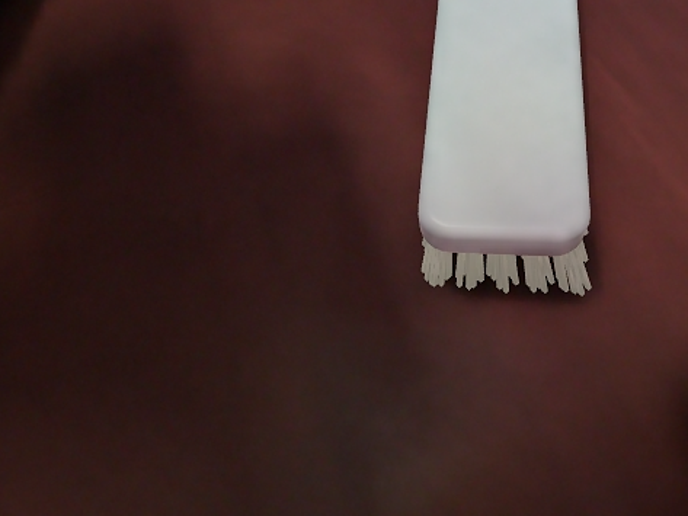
> Compare the depth of pixel 456,333 and pixel 306,105; which is closer to the camera?
pixel 456,333
> Can you tell how far the white shoe brush @ 525,34 is from the camera in m? Just the number.
0.113
> camera-to-pixel 585,105 minus camera-to-pixel 634,505 in m? Just the number.
0.038
> Compare the depth of pixel 88,34 and pixel 133,413. Which is farther?
pixel 88,34
> Find the distance between the white shoe brush @ 525,34 and pixel 88,34. (Unit: m) Just the number.
0.137
> So how far away from us is pixel 582,422 in this picture in m? Just the number.
0.099
> I need the actual distance from pixel 456,333 to pixel 133,413, not the on-screen one. (Unit: m) Just the number.
0.070
